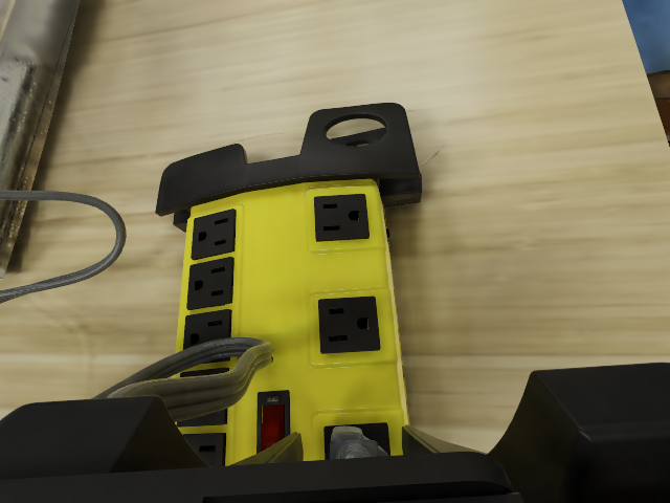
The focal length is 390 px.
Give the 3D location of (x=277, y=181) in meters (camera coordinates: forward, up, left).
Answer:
(0.213, 0.038, 0.032)

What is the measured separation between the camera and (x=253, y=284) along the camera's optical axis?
200mm

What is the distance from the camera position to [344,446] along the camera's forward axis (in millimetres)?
131

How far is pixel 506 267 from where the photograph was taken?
0.22 metres

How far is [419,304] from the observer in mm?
223

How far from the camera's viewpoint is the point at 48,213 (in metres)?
0.31

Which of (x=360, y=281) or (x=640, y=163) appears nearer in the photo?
(x=360, y=281)

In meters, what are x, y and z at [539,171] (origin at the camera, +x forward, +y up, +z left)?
(0.235, 0.049, -0.125)

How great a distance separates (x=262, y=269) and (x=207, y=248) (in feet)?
0.12

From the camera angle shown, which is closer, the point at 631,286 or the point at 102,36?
the point at 631,286

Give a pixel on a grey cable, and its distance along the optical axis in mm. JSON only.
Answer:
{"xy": [209, 397], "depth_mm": 95}

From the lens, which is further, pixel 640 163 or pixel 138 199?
pixel 138 199

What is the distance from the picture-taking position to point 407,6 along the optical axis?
0.30 meters

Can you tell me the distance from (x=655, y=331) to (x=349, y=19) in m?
0.30

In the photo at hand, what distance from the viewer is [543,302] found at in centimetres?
20.9

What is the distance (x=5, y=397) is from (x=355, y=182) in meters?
0.27

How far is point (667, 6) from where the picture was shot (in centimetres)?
96.1

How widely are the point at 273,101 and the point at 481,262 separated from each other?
0.643ft
